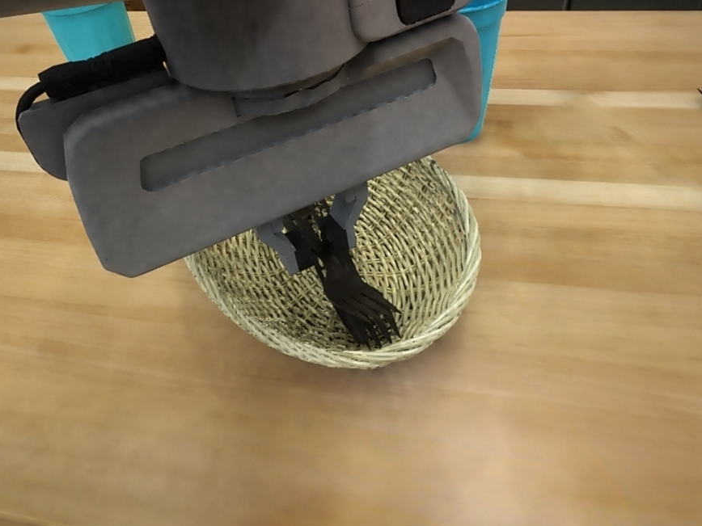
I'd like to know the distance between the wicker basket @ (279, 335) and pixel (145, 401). 10.1 centimeters
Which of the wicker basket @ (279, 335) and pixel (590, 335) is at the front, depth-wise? the wicker basket @ (279, 335)
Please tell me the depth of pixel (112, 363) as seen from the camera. 33.5 centimeters
